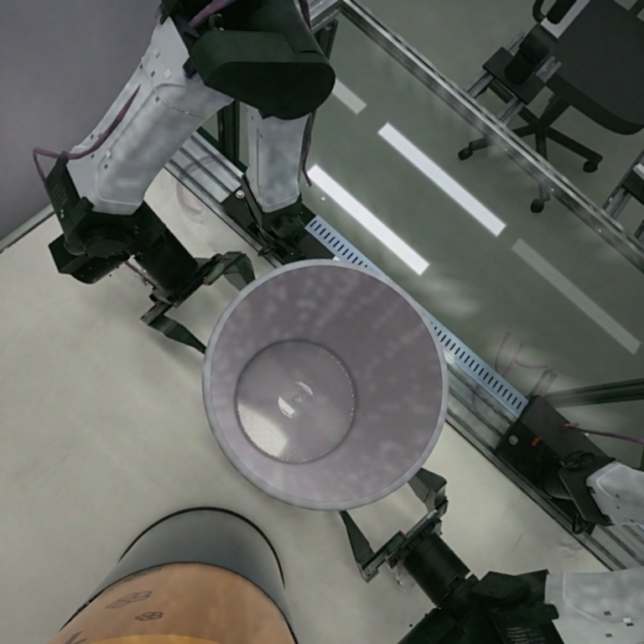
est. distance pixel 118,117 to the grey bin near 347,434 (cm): 51.7
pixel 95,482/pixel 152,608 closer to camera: pixel 152,608
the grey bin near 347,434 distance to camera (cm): 69.1
